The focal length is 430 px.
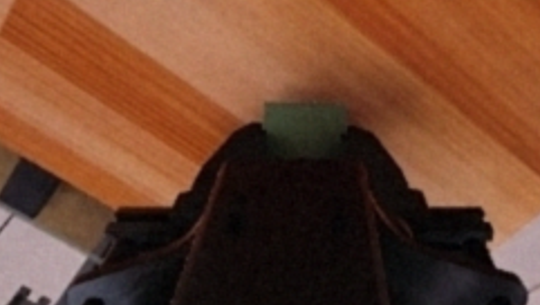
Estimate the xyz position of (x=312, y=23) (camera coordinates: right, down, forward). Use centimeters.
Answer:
(1.6, -4.7, 15.2)

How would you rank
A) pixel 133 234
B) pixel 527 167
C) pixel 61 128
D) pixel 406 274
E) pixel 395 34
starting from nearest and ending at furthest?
1. pixel 406 274
2. pixel 133 234
3. pixel 395 34
4. pixel 527 167
5. pixel 61 128

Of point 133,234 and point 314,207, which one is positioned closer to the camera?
point 314,207

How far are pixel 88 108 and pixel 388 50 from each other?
0.125m

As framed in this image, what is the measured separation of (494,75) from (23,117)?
193 mm

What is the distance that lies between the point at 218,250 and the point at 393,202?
57 mm

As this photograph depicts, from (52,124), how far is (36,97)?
13 millimetres

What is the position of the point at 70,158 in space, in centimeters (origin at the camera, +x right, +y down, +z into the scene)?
(-8.6, 0.1, 20.3)

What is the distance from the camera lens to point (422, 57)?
153 millimetres

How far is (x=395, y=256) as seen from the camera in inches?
3.62

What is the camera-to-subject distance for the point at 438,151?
0.570 ft

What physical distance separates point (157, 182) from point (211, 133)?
38 mm

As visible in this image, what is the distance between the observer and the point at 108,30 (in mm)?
167

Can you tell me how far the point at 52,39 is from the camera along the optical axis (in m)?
0.172

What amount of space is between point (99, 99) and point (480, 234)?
15.1cm

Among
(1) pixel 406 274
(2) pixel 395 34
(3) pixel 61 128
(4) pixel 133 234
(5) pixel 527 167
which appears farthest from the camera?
(3) pixel 61 128

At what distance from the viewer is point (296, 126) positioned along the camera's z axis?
0.148 metres

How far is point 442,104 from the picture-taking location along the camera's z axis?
162 mm

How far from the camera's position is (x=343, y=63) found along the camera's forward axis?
159 mm

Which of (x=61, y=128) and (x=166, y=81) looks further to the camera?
(x=61, y=128)

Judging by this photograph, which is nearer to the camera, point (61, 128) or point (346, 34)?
point (346, 34)

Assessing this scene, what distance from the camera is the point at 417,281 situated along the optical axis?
0.095 metres

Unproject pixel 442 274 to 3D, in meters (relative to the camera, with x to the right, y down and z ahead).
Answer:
(0.037, 0.026, 0.093)
